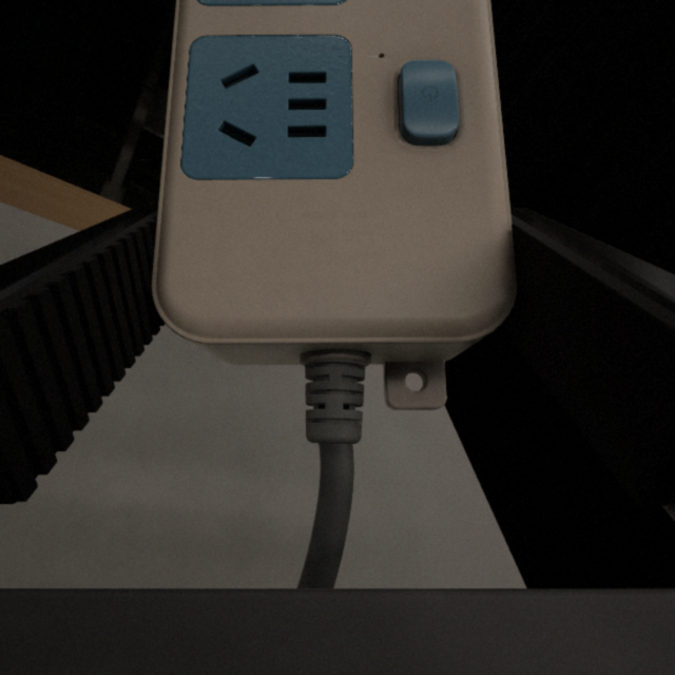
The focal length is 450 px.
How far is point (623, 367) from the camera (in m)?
0.053
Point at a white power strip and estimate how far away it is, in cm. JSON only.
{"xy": [322, 142], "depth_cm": 9.0}
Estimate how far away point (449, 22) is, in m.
0.096
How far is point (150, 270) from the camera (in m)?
0.087
